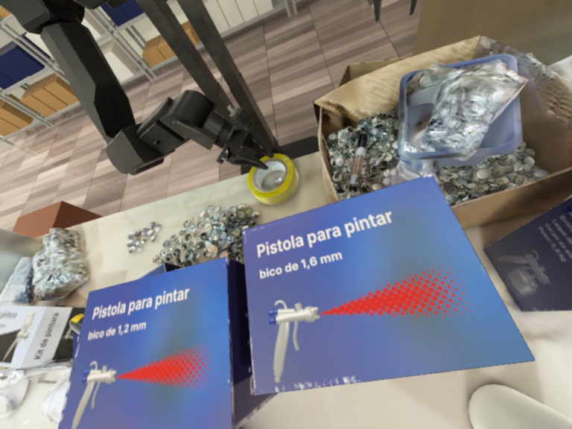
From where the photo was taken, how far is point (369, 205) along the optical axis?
0.185 metres

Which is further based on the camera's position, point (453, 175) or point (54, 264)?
point (54, 264)

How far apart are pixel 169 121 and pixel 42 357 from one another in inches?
23.17

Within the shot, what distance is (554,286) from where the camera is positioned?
0.266 m

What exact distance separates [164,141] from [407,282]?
0.557m

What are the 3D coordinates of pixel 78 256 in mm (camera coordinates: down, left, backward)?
(125, 617, -675)

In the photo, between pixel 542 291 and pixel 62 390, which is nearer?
pixel 542 291

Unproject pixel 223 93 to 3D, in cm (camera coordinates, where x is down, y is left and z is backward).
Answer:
(-47.1, 24.2, -88.4)

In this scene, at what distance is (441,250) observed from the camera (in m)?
0.157

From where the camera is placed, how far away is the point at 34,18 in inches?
18.25

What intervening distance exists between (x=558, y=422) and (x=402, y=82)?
0.464m

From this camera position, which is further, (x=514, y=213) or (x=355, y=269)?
(x=514, y=213)

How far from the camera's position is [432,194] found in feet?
0.568

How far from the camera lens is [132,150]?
533 millimetres

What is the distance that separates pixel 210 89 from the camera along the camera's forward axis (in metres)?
0.808

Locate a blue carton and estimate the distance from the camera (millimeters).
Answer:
(365, 258), 170 millimeters

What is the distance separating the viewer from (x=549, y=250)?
25.8 cm

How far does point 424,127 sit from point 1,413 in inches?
43.72
